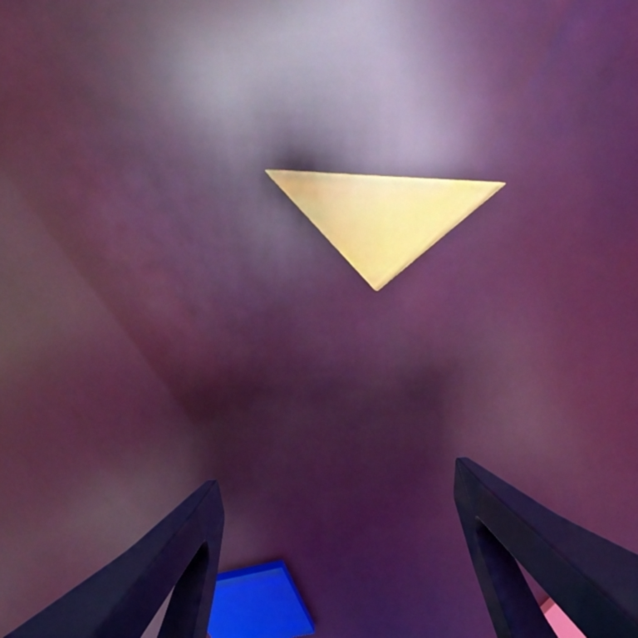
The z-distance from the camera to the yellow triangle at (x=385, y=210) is 113 millimeters.
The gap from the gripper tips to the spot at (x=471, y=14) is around 128 millimeters.
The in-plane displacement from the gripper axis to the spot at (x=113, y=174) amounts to 63 millimeters to the left and 80 millimeters up.
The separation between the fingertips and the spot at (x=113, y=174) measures 108 millimeters.
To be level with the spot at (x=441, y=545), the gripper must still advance 41 millimeters.
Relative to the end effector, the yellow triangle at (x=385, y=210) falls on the right.
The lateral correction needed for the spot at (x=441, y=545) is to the right.
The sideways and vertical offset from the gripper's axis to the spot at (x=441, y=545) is 50 millimeters to the right and 73 millimeters down.
